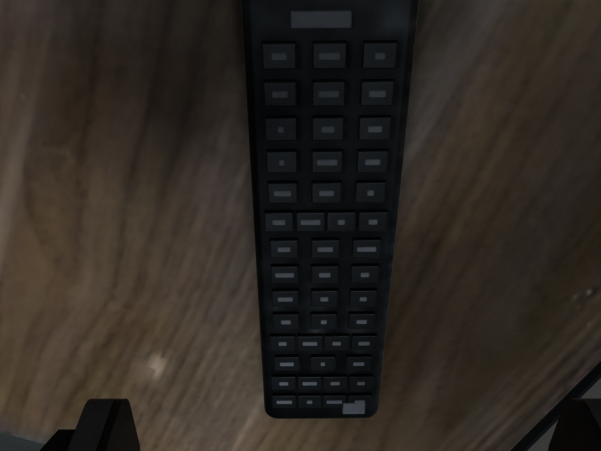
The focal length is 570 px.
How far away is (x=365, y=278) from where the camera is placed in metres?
0.171

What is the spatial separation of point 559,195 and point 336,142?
3.07 inches

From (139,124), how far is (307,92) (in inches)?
2.13

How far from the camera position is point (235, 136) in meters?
0.168

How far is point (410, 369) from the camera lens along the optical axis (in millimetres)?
220

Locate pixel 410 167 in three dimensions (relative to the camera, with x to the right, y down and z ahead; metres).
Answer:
(0.033, -0.018, 0.173)

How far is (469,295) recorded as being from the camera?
0.656ft

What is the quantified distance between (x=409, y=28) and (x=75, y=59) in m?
0.089

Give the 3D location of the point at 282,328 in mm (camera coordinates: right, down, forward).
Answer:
(-6, 33, 182)

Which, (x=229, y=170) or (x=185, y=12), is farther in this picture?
(x=229, y=170)

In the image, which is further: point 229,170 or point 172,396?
point 172,396

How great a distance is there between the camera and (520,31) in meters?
0.152

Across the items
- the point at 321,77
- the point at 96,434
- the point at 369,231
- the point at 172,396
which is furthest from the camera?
the point at 172,396

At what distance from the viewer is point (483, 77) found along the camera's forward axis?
15.9cm

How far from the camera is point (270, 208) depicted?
0.524ft

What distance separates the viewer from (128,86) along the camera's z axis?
0.524ft
